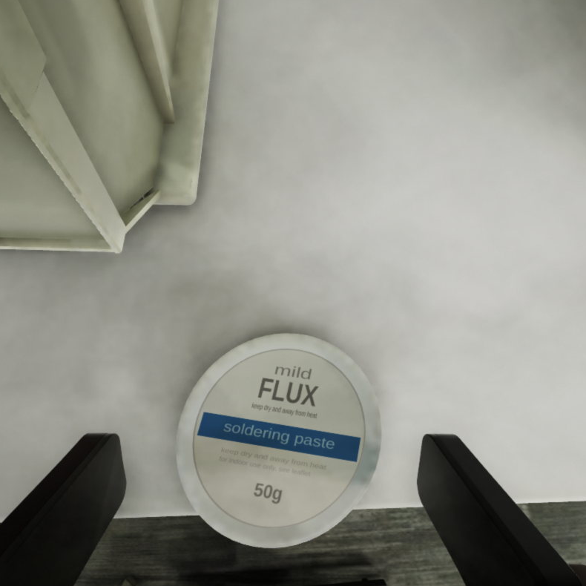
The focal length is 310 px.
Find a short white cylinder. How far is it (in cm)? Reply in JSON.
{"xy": [285, 461], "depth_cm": 8.4}
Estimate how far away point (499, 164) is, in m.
0.144
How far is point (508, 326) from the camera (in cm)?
12.5
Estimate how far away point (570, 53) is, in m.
0.162
